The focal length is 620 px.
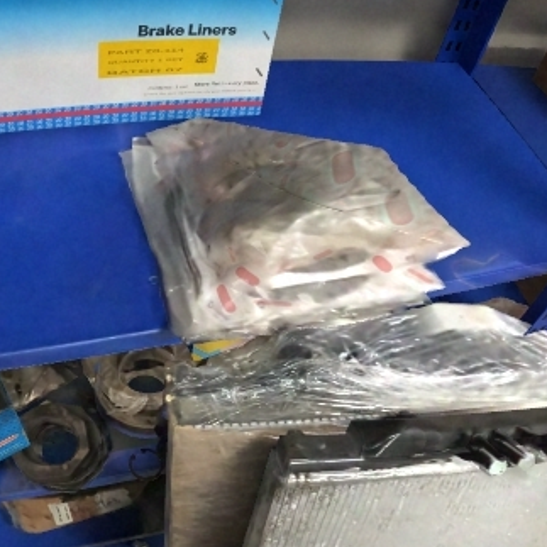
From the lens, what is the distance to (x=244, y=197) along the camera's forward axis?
558 mm

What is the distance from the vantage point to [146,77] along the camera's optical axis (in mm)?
629

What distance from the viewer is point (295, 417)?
713 mm

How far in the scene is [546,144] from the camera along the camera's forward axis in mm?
813

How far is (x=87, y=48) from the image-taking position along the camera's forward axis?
58.0 cm

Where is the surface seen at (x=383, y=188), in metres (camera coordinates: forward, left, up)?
(0.603, -0.108, 0.083)

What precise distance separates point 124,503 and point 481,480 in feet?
1.95

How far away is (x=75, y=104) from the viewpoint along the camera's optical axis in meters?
0.62

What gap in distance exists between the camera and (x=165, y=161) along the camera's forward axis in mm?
609

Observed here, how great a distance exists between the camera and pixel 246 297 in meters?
0.51

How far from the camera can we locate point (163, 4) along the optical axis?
570 millimetres

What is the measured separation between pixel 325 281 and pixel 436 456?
13.20 inches

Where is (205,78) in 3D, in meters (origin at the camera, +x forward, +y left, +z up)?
(0.654, 0.075, 0.211)

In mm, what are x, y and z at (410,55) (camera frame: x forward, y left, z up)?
(948, -221, 352)
